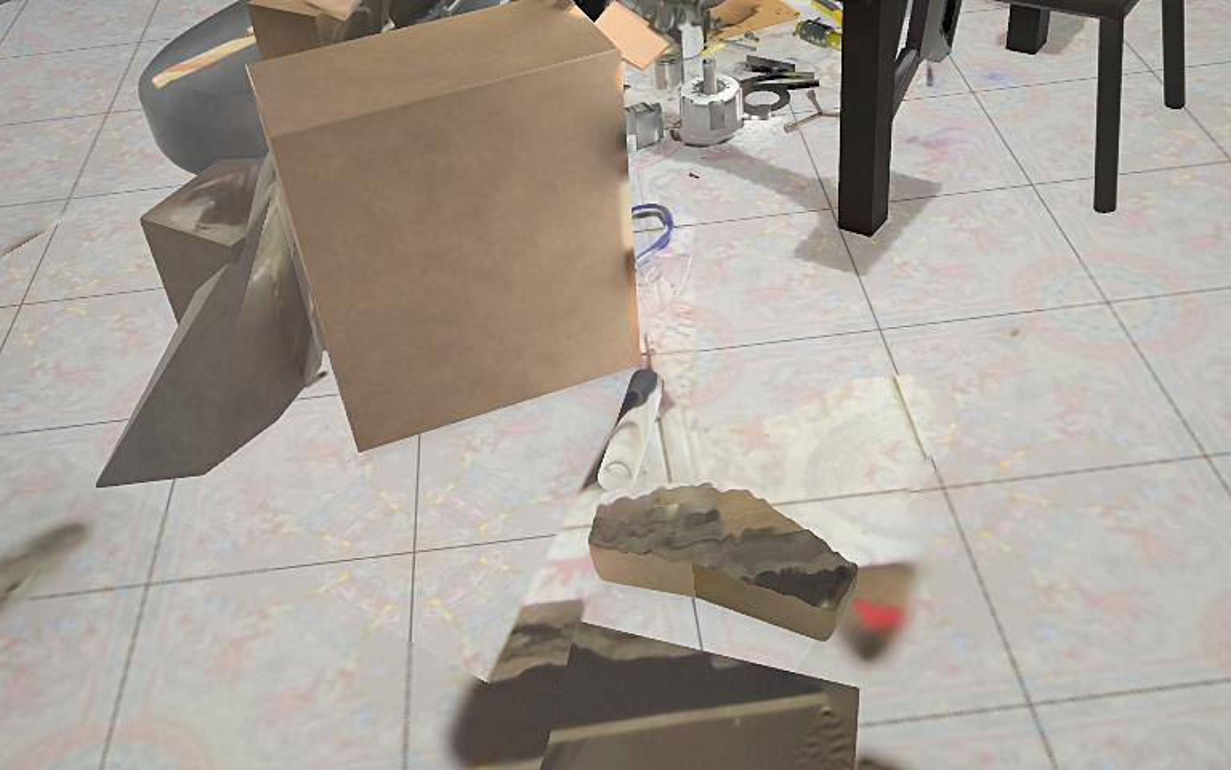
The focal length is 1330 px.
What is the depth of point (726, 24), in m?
2.418
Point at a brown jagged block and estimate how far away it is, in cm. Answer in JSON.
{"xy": [725, 559], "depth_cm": 133.1}
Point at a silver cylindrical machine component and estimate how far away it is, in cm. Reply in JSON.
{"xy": [722, 100], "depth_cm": 205.7}
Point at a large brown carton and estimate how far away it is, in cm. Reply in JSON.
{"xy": [439, 148], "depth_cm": 138.3}
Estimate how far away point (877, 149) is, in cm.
177.1
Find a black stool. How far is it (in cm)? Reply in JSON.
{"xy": [1105, 113], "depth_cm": 177.4}
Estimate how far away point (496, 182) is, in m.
1.432
